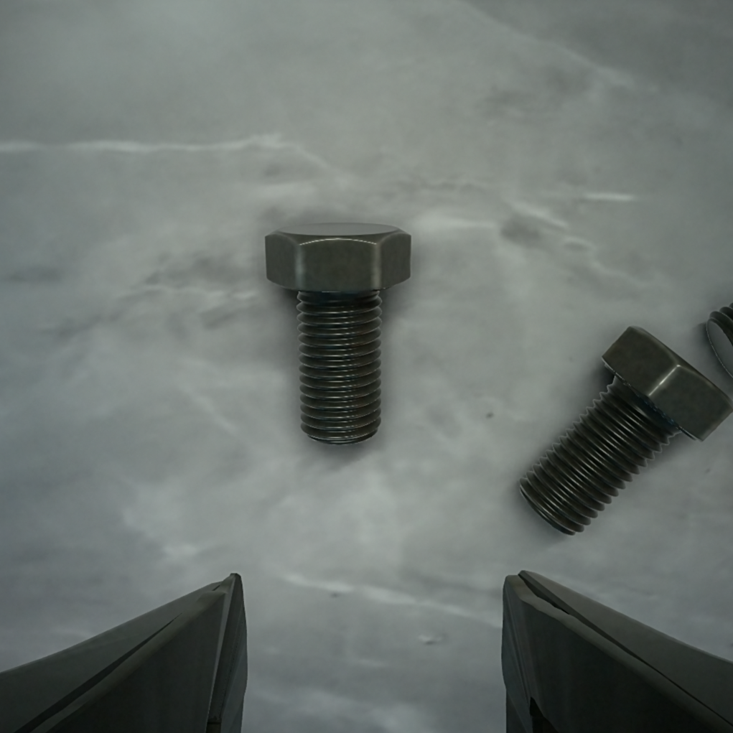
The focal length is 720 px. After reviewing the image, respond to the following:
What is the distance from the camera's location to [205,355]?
149mm

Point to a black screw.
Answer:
(327,252)

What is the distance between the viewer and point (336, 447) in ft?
0.50

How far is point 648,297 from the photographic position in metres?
0.15

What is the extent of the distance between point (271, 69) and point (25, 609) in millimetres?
125

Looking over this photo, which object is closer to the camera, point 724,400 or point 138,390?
point 724,400

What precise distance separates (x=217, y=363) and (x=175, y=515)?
0.03 m

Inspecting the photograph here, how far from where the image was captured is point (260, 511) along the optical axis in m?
0.15

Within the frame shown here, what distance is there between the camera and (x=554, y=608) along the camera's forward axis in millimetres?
63

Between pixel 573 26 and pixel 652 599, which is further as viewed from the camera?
pixel 652 599

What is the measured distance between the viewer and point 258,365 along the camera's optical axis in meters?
0.15

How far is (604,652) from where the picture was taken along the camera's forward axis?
1.88 inches

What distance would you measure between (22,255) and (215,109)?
4.8 centimetres

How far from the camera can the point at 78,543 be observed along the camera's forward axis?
155mm

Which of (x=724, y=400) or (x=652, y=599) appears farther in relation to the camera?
(x=652, y=599)

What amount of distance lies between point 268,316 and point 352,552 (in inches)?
2.14

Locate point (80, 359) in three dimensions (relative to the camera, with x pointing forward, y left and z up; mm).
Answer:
(148, 59, 1)

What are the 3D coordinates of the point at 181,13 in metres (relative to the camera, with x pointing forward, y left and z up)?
(0.137, 0.035, 0.067)
